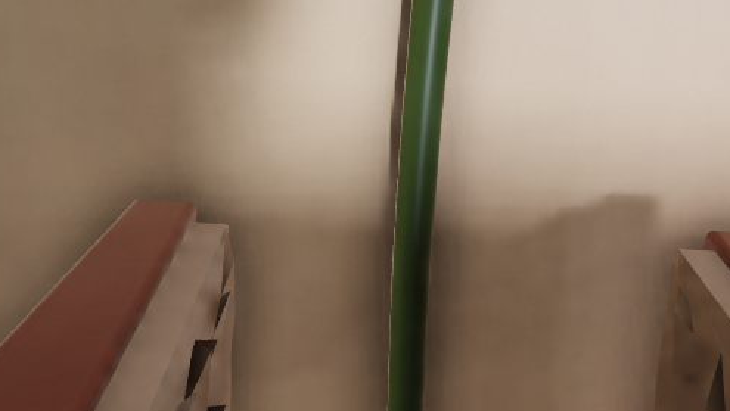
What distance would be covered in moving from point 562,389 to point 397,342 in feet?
0.04

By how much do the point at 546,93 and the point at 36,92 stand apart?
34 mm

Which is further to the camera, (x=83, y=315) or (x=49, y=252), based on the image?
(x=49, y=252)

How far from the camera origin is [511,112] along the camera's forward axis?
8.2 centimetres

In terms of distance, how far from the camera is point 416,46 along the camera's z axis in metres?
0.08

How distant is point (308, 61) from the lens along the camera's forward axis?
8.1 cm

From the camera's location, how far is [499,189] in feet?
0.27

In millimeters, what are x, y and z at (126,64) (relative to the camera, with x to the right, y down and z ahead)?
(-16, -9, 81)

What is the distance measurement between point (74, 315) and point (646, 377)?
0.157ft

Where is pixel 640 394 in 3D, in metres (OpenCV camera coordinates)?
(0.019, 0.013, 0.087)

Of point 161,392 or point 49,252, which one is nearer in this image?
point 161,392

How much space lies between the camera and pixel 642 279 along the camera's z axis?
85 millimetres

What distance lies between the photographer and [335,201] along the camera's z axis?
8.4 centimetres

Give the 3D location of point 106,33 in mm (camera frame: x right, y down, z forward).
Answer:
(-17, -11, 81)

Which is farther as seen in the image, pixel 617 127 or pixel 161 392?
pixel 617 127

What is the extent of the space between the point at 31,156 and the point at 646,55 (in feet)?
0.14

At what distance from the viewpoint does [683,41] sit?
8.0 centimetres

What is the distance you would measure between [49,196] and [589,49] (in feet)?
0.12

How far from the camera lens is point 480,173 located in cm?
8.3

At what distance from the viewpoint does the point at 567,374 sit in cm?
8.7
